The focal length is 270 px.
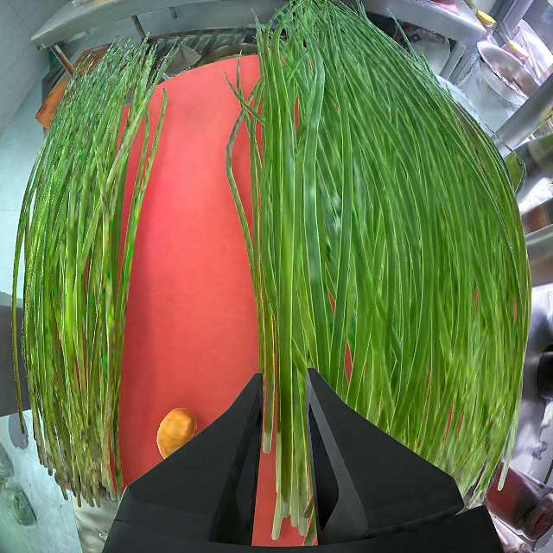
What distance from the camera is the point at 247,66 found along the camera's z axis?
0.196 metres

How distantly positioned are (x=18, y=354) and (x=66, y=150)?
0.311 meters

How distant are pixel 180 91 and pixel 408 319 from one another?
0.247m

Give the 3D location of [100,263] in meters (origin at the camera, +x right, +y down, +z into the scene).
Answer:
(-0.106, -0.008, 0.142)

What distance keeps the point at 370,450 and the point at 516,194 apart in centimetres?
22.7

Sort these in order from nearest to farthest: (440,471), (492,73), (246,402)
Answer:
(440,471) → (246,402) → (492,73)

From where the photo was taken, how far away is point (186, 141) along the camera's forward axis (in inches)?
7.16

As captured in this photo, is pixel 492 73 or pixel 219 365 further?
pixel 492 73

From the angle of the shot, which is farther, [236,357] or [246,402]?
[236,357]

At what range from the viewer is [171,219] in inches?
6.73

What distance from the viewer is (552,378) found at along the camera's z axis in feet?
0.724

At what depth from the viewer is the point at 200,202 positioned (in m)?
0.172

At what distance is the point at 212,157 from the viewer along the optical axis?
17.8 cm

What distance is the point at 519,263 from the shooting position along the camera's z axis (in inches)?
4.83

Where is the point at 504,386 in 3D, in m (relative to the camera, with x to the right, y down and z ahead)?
(0.146, 0.071, 0.123)

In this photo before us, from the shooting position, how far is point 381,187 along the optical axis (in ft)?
0.452

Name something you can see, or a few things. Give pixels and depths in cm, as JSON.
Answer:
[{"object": "green onion handful", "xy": [74, 303], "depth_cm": 13.4}]

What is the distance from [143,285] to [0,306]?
11.05 inches
